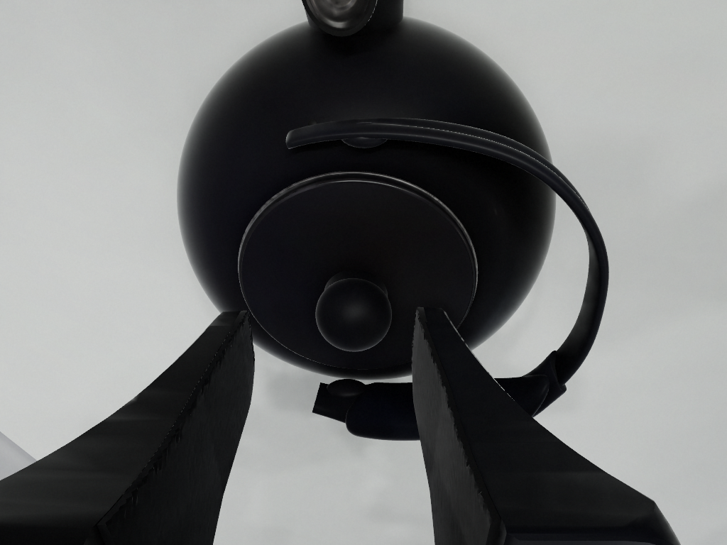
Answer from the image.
What's the camera depth reading for the black teapot lid at column 328, row 273?
0.151 meters
What depth would a depth sensor at the camera report for the surface at column 540, row 480?
0.068 meters
Say whether the surface at column 378, row 445 is located less than 0.54 meters from the camera that shot this.
yes
